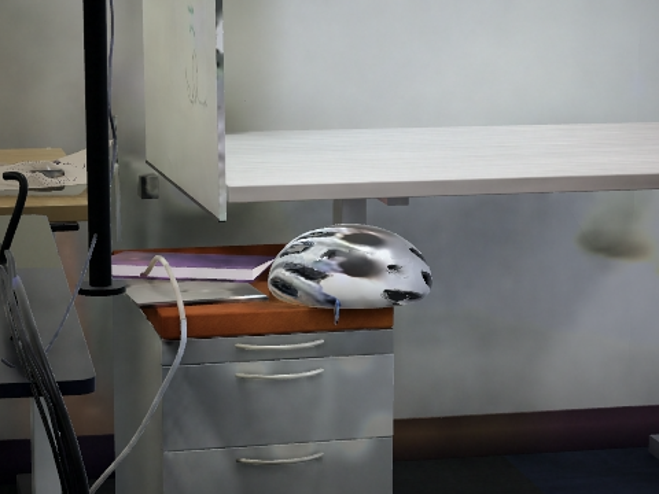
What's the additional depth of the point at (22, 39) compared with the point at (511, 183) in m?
0.55
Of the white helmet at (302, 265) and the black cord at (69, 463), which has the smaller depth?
black cord
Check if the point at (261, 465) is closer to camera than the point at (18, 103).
yes
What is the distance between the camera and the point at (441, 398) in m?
4.21
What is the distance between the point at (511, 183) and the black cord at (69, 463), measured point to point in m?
1.57
